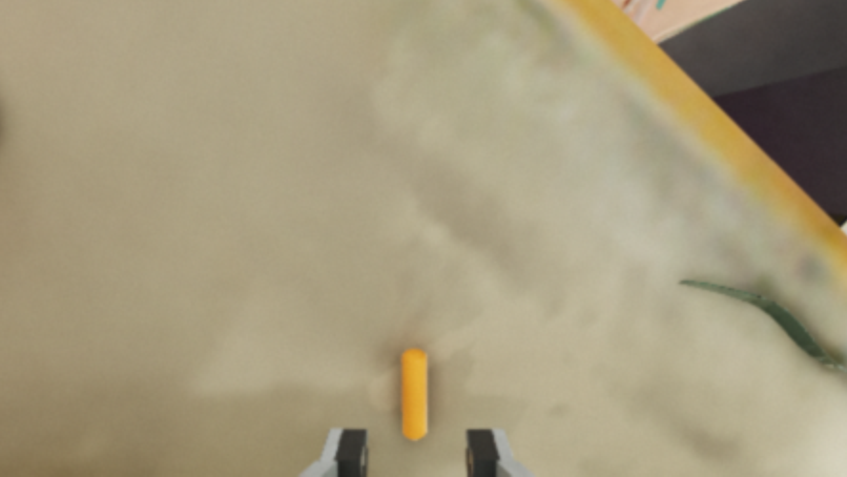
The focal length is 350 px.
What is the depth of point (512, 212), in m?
0.178
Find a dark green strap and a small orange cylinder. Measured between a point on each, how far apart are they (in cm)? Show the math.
Dark green strap: pixel (794, 329), depth ≈ 18.4 cm
Small orange cylinder: pixel (416, 428), depth ≈ 17.5 cm
Gap across the image ≈ 20.5 cm
Depth gap = 18.4 - 17.5 = 0.9 cm
Distance = sqrt(gap across the image^2 + depth gap^2) = sqrt(20.5^2 + 0.9^2) = 20.5 cm
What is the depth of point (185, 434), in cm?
18.7
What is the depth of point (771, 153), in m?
0.270
